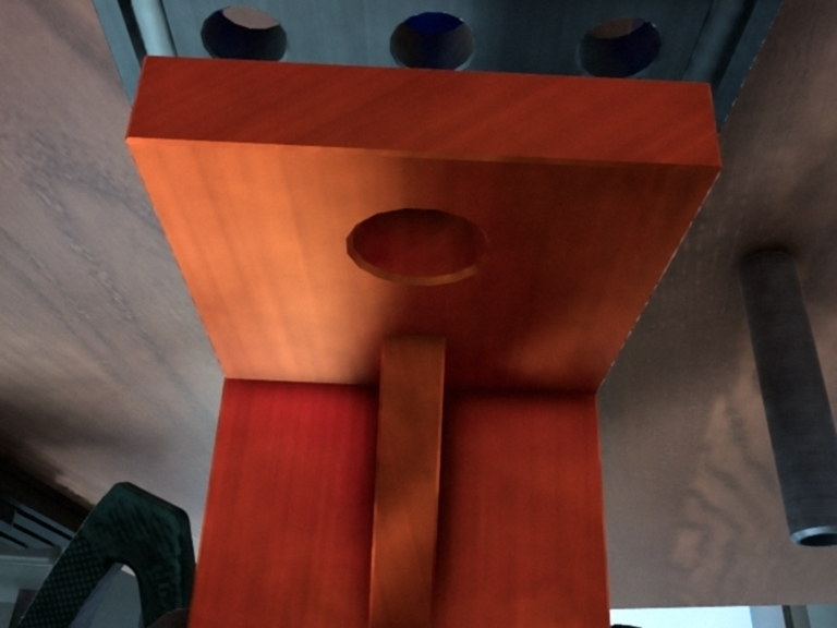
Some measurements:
The TCP must translate sideways to align with the pipe, by 11.9 cm to the right.
The depth at the pipe is 28.2 cm.
